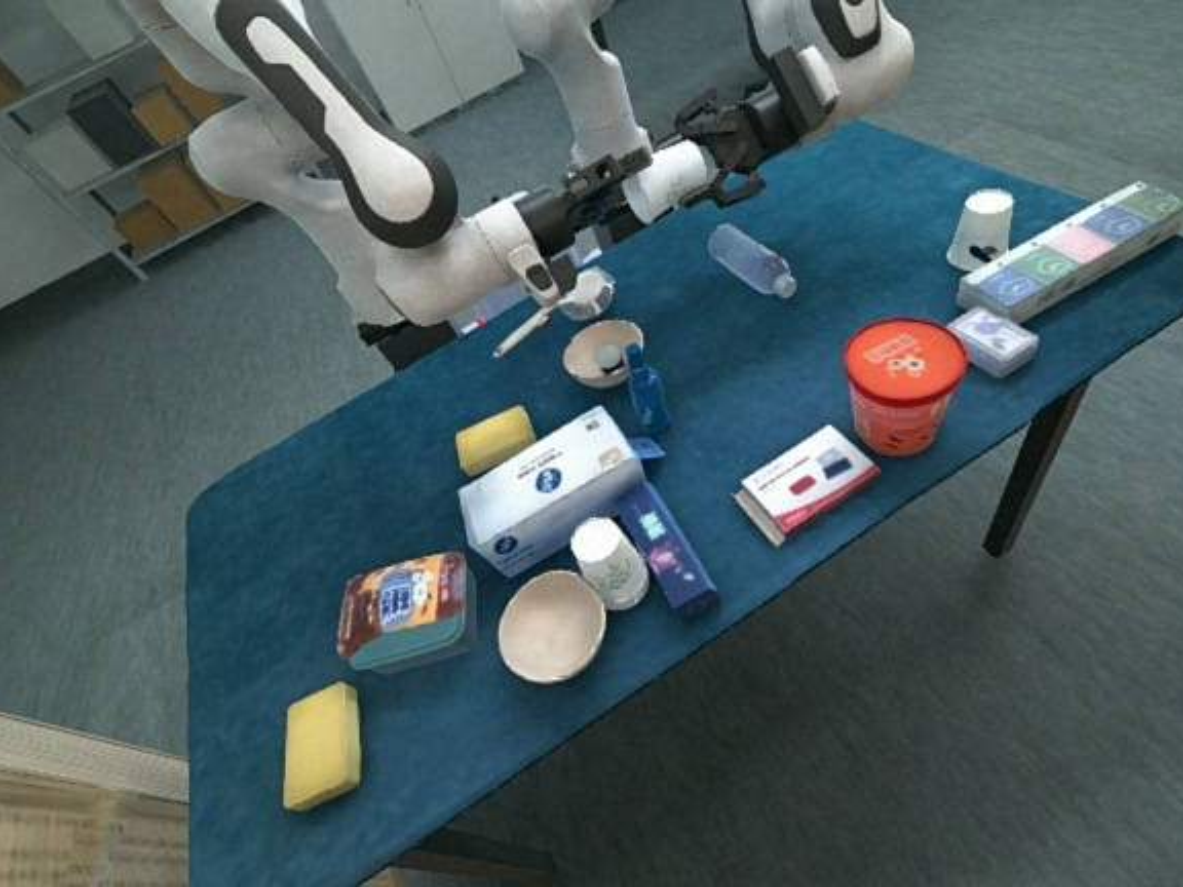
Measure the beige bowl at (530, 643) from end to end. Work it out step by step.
True size: about 11.6 cm
Edge pixels: (552, 570), (552, 681)
Apparent size = 681 - 570 = 111 px
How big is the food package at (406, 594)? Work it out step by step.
True size: about 16.2 cm
Edge pixels: (339, 622), (464, 572)
Apparent size = sqrt((464 - 339)^2 + (622 - 572)^2) = 135 px
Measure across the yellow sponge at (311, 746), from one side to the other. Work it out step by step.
True size: about 8.3 cm
Edge pixels: (285, 746), (361, 746)
Apparent size = 361 - 285 = 76 px
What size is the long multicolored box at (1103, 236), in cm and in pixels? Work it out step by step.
True size: about 28.3 cm
Edge pixels: (982, 305), (1175, 197)
Apparent size = sqrt((1175 - 982)^2 + (305 - 197)^2) = 221 px
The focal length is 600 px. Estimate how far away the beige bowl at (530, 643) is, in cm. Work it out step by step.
Distance = focal length * true size / apparent size = 600 * 11.6 / 111 = 62.7 cm
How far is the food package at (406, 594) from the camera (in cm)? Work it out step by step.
Distance = focal length * true size / apparent size = 600 * 16.2 / 135 = 72.0 cm
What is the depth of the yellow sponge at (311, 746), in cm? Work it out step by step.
Distance = focal length * true size / apparent size = 600 * 8.3 / 76 = 65.5 cm
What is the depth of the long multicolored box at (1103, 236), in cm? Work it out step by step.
Distance = focal length * true size / apparent size = 600 * 28.3 / 221 = 76.8 cm
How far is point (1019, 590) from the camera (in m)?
1.28
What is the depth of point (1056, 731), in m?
1.12
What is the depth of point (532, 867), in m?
1.09
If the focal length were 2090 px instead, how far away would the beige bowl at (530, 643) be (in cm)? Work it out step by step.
Distance = focal length * true size / apparent size = 2090 * 11.6 / 111 = 218.4 cm
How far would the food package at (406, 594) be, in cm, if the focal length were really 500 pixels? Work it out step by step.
Distance = focal length * true size / apparent size = 500 * 16.2 / 135 = 60.0 cm
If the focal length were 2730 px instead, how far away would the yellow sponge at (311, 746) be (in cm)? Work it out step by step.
Distance = focal length * true size / apparent size = 2730 * 8.3 / 76 = 298.1 cm
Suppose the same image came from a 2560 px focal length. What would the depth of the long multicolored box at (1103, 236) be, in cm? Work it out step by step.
Distance = focal length * true size / apparent size = 2560 * 28.3 / 221 = 327.8 cm
